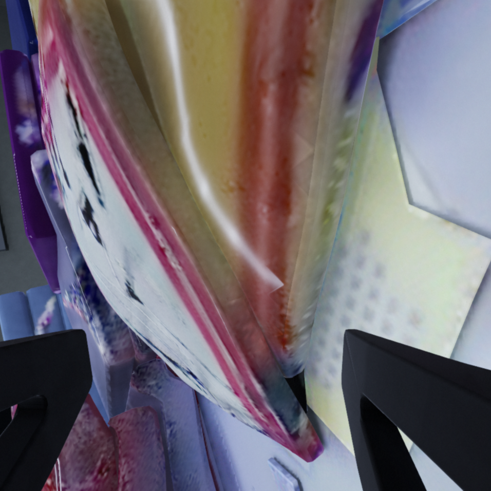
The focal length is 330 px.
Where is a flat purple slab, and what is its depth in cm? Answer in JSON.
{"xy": [46, 240], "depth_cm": 48.3}
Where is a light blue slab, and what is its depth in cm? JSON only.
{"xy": [21, 324], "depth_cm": 72.5}
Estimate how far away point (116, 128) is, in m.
0.16
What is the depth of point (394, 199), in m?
0.16
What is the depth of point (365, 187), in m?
0.18
